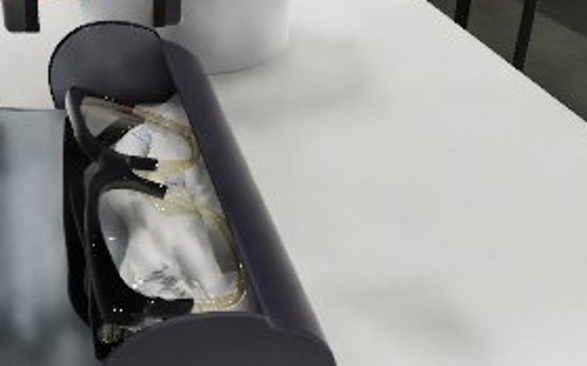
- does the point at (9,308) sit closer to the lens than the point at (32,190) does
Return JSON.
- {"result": true}
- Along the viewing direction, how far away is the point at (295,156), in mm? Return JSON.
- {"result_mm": 310}
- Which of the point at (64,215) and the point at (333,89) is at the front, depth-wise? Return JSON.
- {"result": "point at (64,215)"}
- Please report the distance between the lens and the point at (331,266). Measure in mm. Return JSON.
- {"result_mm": 255}
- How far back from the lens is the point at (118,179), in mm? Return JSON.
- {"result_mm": 242}
